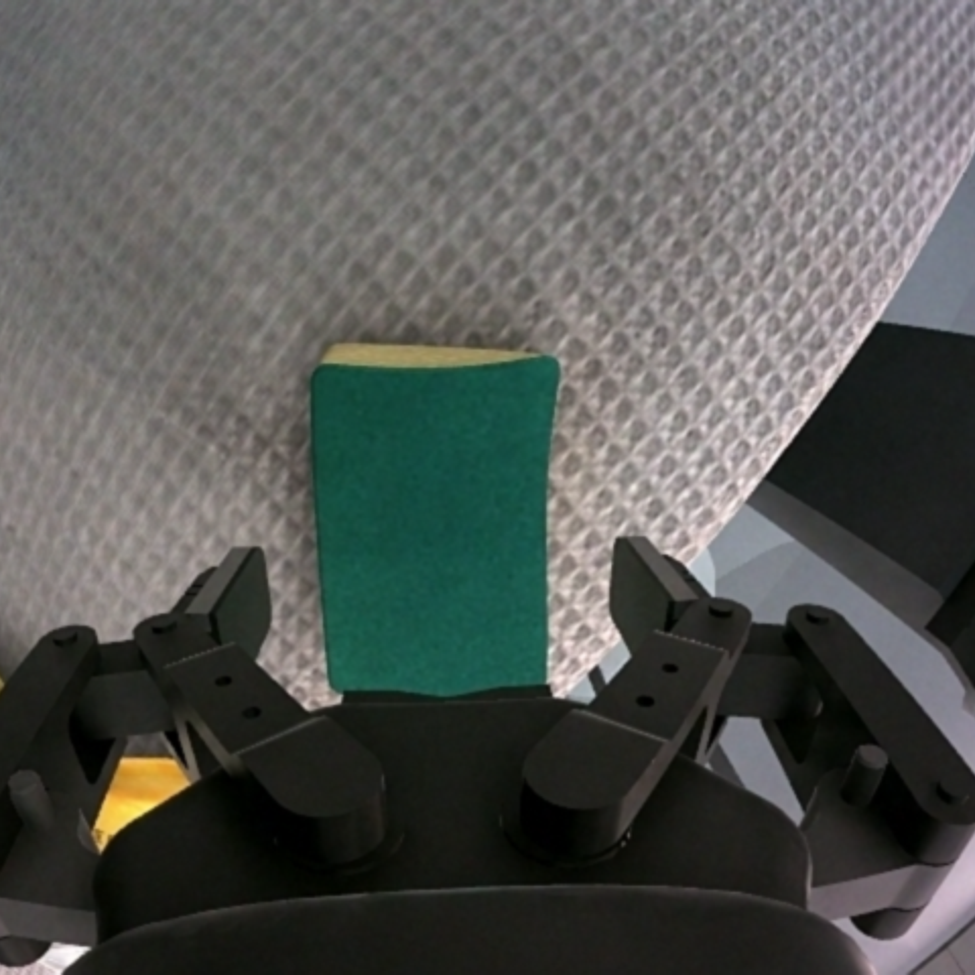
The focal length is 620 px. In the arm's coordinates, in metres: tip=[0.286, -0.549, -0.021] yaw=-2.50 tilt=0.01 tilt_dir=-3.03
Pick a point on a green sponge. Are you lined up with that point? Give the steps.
Green sponge: pixel (429, 567)
Going straight down, the gripper lands at: (438, 558)
Offset right in the image: about -0.002 m
Offset up in the image: about -0.002 m
Image right, in the arm's axes = (cos(yaw), sin(yaw)) = (cos(-2.50), sin(-2.50)) = (-0.801, -0.598)
Image up, in the arm's axes = (-sin(yaw), cos(yaw)) = (0.598, -0.801)
Move = offset right * image right + offset up * image up = -0.002 * (-0.801, -0.598) + (-0.002) * (0.598, -0.801) = (0.000, 0.003) m
New position = tip + move = (0.286, -0.549) + (0.000, 0.003) = (0.286, -0.546) m
Length of the move = sqrt(0.000^2 + 0.003^2) = 0.003 m
Lined up (within 0.02 m)? 0.003 < 0.02, so yes
